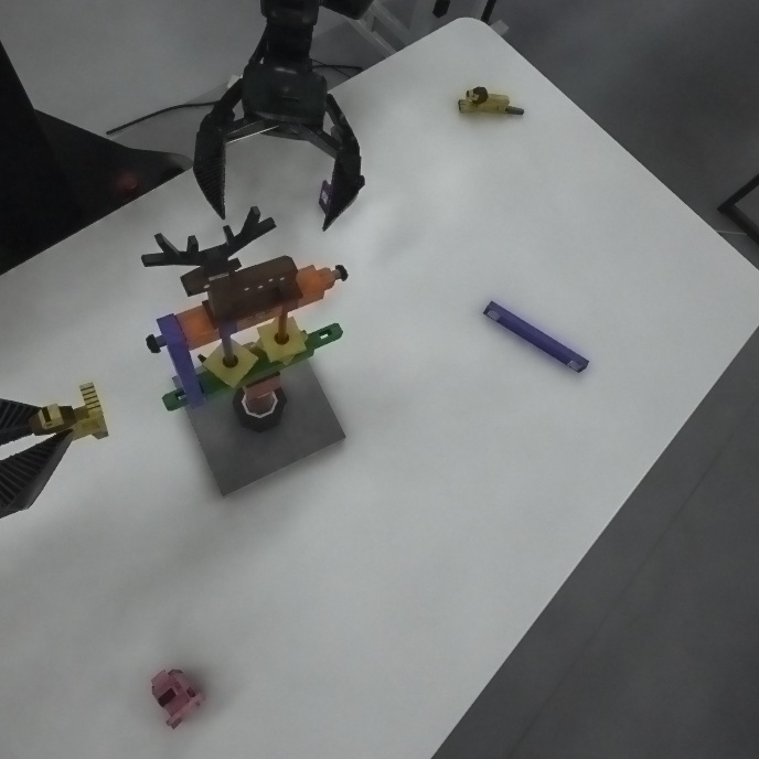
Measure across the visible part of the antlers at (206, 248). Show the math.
Real span ≈ 5.9 cm
Edges: (144, 266), (268, 231)
Apparent span = sqrt((268 - 144)^2 + (266 - 231)^2) = 129 px
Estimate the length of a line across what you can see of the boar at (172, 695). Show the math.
Real span ≈ 3.5 cm
Edges: (155, 676), (186, 710)
Apparent span = sqrt((186 - 155)^2 + (710 - 676)^2) = 46 px
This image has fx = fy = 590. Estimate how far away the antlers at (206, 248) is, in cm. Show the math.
Distance from the camera = focal length * real span / apparent span = 590 * 5.9 / 129 = 27.0 cm
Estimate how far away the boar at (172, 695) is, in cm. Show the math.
Distance from the camera = focal length * real span / apparent span = 590 * 3.5 / 46 = 44.9 cm
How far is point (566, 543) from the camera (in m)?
0.602
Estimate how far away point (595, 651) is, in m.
1.335
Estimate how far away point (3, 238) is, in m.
1.018
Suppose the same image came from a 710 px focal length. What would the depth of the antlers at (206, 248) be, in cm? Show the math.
Distance from the camera = focal length * real span / apparent span = 710 * 5.9 / 129 = 32.5 cm
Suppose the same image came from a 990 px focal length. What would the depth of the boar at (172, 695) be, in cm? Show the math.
Distance from the camera = focal length * real span / apparent span = 990 * 3.5 / 46 = 75.3 cm
